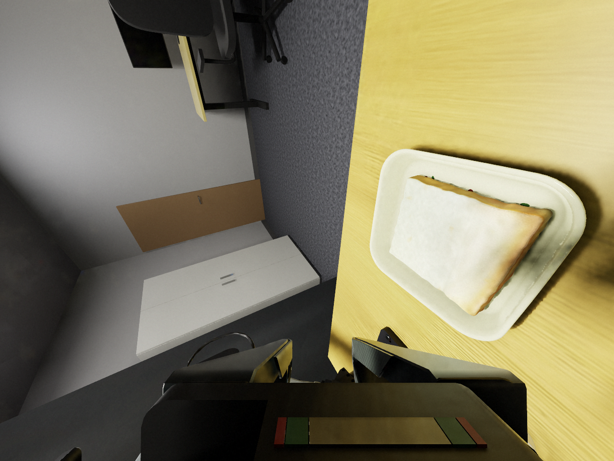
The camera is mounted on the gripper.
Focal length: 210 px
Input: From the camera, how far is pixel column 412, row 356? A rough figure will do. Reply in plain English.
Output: Pixel column 412, row 356 lies at roughly 0.07 metres from the camera.
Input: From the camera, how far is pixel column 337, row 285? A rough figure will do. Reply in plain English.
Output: Pixel column 337, row 285 lies at roughly 0.46 metres from the camera.
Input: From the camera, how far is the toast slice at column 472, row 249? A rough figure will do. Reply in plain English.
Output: The toast slice at column 472, row 249 lies at roughly 0.18 metres from the camera.
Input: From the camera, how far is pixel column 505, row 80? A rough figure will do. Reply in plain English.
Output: Pixel column 505, row 80 lies at roughly 0.15 metres from the camera.
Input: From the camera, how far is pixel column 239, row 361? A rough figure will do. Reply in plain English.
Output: Pixel column 239, row 361 lies at roughly 0.06 metres from the camera.
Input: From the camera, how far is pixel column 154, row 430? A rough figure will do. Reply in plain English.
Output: Pixel column 154, row 430 lies at roughly 0.04 metres from the camera.
